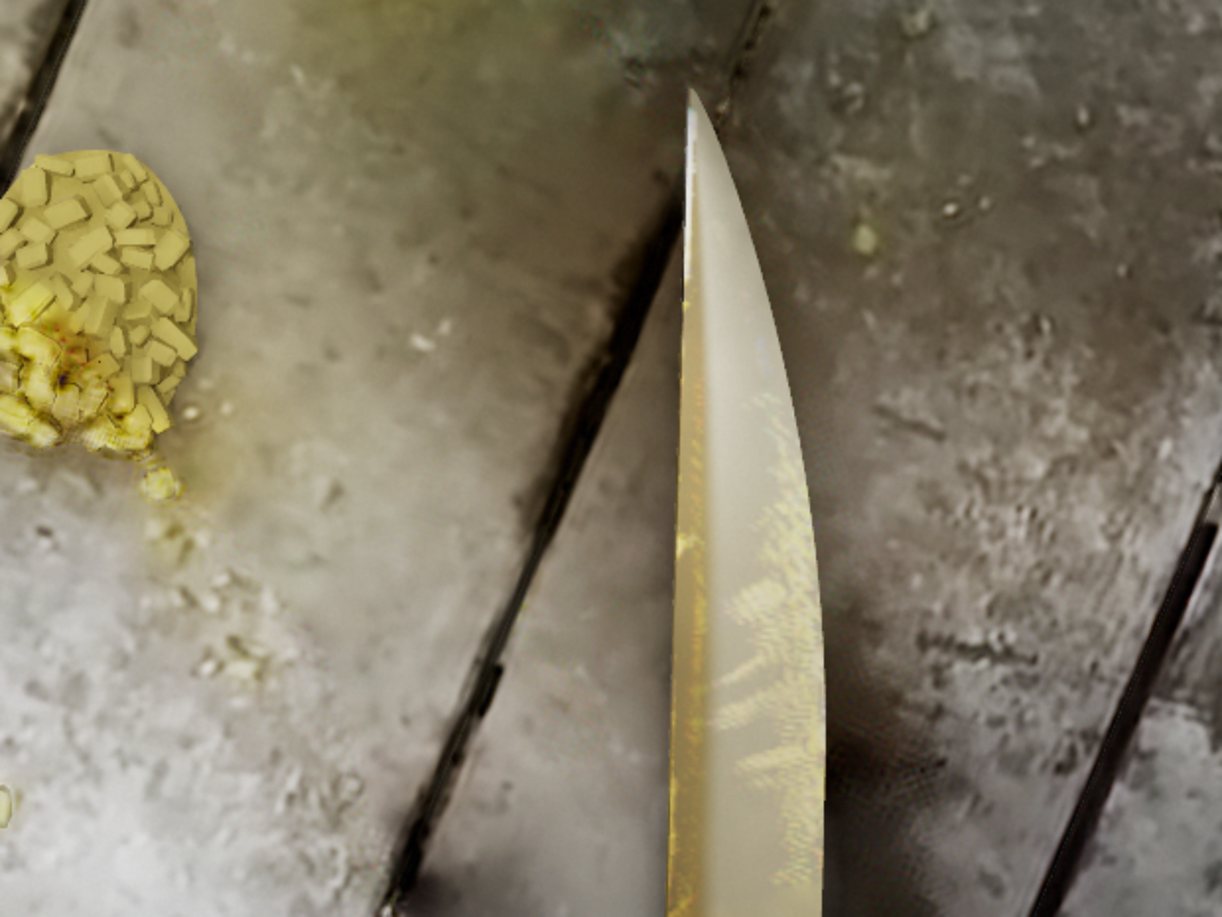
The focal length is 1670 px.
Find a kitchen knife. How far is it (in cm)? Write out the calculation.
Position in the image: (742, 458)
Endpoints: (676, 502), (809, 506)
Span in the image = √((809 - 676)² + (506 - 502)²) = 133 px
Physical span ≈ 1.9 cm
Depth = focal length · physical span / span in the image = 1670 · 1.9 / 133 = 23.9 cm
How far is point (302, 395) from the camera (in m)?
0.24
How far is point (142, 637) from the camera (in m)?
0.24
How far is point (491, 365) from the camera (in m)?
0.24
